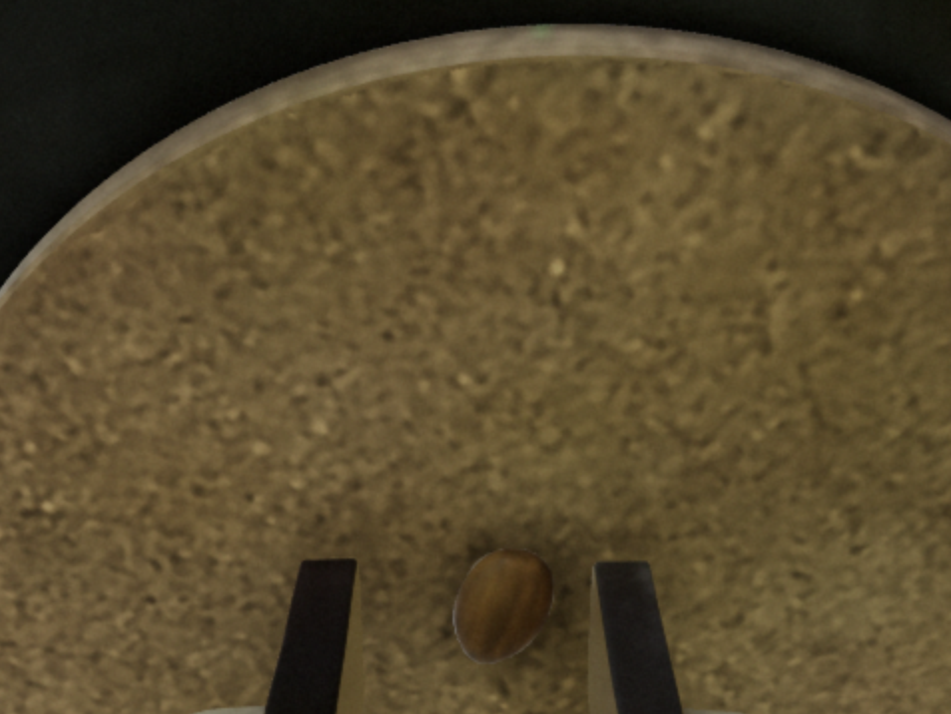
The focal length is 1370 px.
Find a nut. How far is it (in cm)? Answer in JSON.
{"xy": [485, 623], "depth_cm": 18.4}
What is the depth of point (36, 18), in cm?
15.2
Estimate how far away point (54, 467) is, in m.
0.18
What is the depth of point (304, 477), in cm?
17.9
